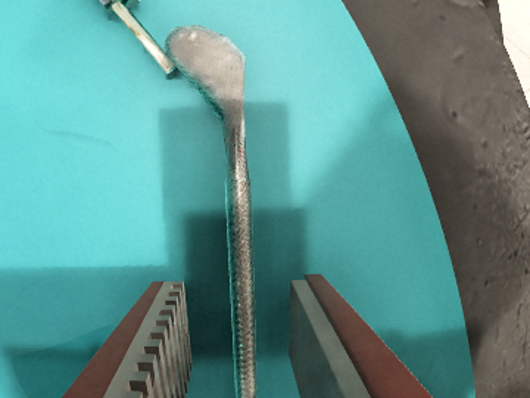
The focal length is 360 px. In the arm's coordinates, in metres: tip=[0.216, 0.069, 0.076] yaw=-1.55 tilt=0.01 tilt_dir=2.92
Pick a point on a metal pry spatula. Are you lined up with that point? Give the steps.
Metal pry spatula: pixel (214, 83)
Spot straight below the gripper: (238, 310)
Offset right in the image: about -0.003 m
Offset up in the image: about 0.049 m
Image right, in the arm's axes = (cos(yaw), sin(yaw)) = (cos(-1.55), sin(-1.55)) = (0.021, -1.000)
Image up, in the arm's axes = (-sin(yaw), cos(yaw)) = (1.000, 0.021)
Move = offset right * image right + offset up * image up = -0.003 * (0.021, -1.000) + 0.049 * (1.000, 0.021) = (0.049, 0.004) m
Goal = tip + move = (0.216, 0.069) + (0.049, 0.004) = (0.265, 0.073) m
Distance to move = sqrt(0.049^2 + 0.004^2) = 0.049 m
Lined up (within 0.02 m)? 0.049 >= 0.02, so no
